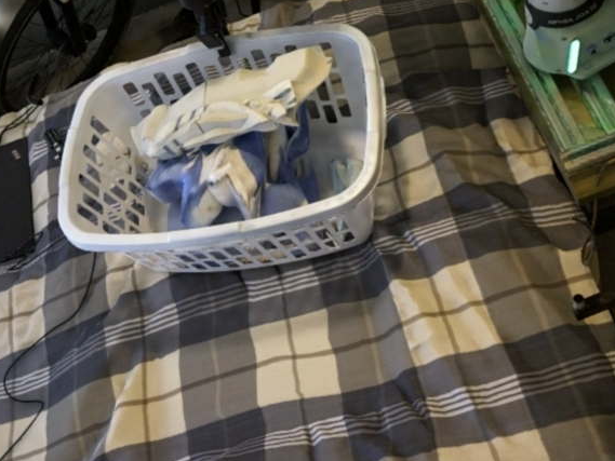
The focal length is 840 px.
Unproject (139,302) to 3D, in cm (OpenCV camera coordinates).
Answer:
(-33.3, 14.4, 165.2)

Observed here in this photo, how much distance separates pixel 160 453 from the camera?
1486 mm

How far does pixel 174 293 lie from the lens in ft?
5.35

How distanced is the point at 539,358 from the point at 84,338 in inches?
33.84

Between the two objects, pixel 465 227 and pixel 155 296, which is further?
pixel 155 296

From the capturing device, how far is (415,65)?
1.73 meters

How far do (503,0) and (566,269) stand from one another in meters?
0.57

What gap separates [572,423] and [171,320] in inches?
29.98

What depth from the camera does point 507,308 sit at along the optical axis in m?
1.40

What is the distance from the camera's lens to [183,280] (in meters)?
1.64

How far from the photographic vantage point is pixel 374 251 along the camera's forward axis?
1.53 meters

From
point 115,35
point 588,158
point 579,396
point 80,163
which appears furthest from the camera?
point 115,35

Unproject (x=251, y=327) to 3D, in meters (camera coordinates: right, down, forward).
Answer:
(-0.106, 0.183, 1.567)

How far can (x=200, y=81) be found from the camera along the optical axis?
186.8 centimetres

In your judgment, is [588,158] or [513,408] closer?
[513,408]

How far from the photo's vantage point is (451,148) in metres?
1.57

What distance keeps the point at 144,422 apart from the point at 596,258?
865 mm
